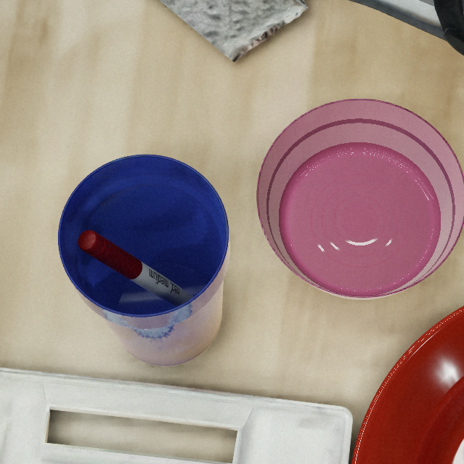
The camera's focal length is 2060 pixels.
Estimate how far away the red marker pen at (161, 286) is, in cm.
117.7
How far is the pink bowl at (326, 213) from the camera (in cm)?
119.0
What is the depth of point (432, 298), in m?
1.197
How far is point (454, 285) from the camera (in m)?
1.199
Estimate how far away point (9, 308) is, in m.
1.201
